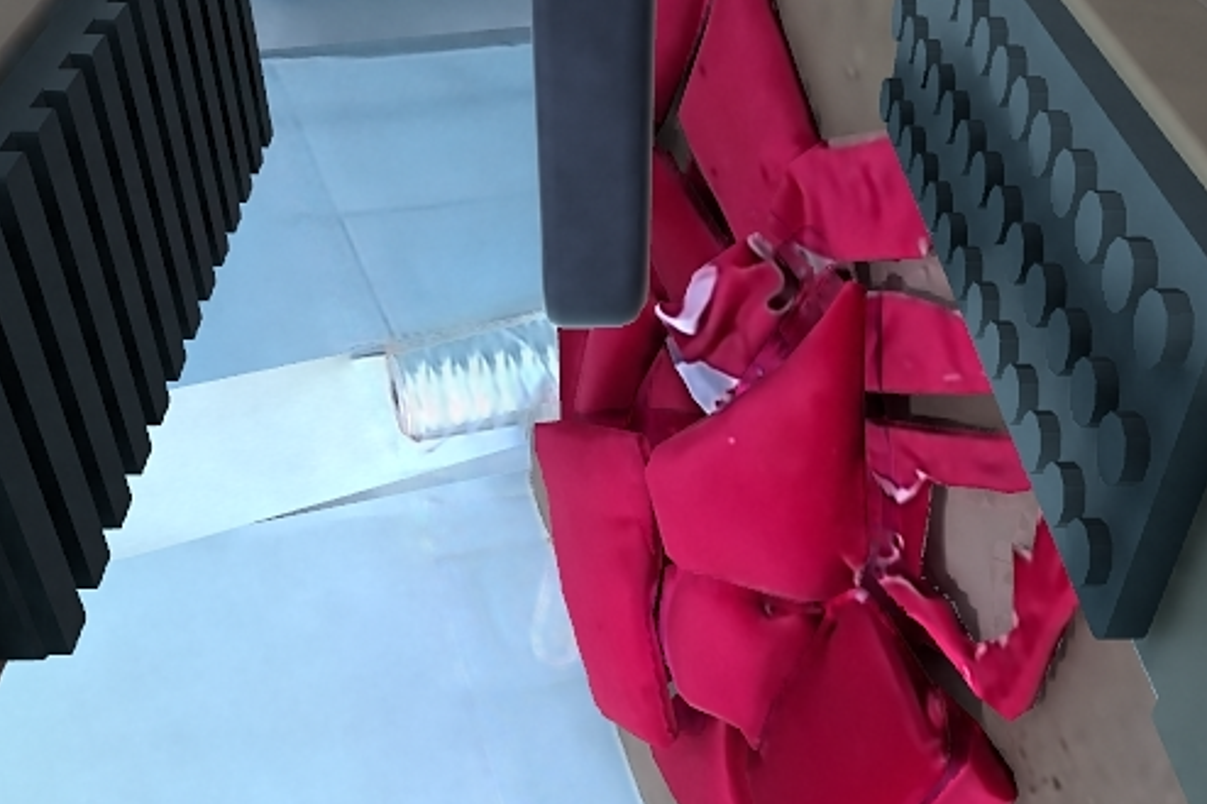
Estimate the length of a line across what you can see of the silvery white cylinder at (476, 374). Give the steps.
True span ≈ 7.2 cm
Endpoints: (467, 337), (487, 417)
Span in the image = √((487 − 467)² + (417 − 337)²) = 82 px
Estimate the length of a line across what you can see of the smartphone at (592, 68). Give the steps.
True span ≈ 1.3 cm
Endpoints: (533, 68), (654, 68)
Span in the image = 654 − 533 = 121 px
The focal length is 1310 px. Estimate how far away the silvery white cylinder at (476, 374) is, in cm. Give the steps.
Depth = focal length × true span ÷ span in the image = 1310 × 7.2 ÷ 82 = 115.0 cm
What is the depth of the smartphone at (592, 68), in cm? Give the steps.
Depth = focal length × true span ÷ span in the image = 1310 × 1.3 ÷ 121 = 14.1 cm
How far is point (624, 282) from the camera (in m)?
0.153
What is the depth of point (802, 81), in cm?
65.2
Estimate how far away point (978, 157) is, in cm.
7.3
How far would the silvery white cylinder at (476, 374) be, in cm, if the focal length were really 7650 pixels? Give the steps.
Depth = focal length × true span ÷ span in the image = 7650 × 7.2 ÷ 82 = 671.7 cm
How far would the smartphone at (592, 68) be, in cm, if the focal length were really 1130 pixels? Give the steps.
Depth = focal length × true span ÷ span in the image = 1130 × 1.3 ÷ 121 = 12.1 cm
